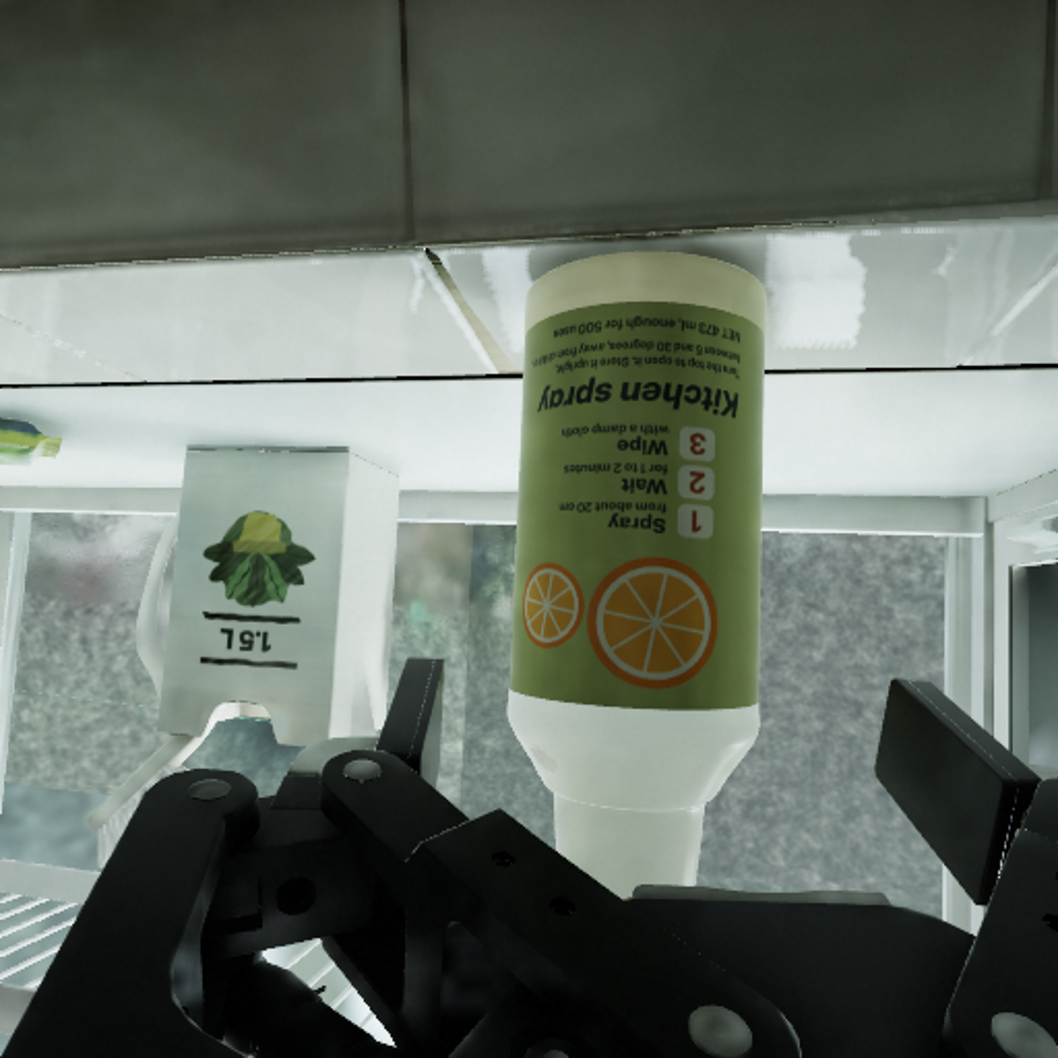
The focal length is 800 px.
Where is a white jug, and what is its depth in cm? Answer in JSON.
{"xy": [273, 561], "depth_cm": 47.5}
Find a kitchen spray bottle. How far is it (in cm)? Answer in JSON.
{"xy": [600, 563], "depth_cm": 19.3}
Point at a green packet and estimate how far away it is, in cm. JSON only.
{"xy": [19, 439], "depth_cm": 43.1}
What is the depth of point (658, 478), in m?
0.192
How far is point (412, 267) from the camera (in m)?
0.222
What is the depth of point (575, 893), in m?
0.079
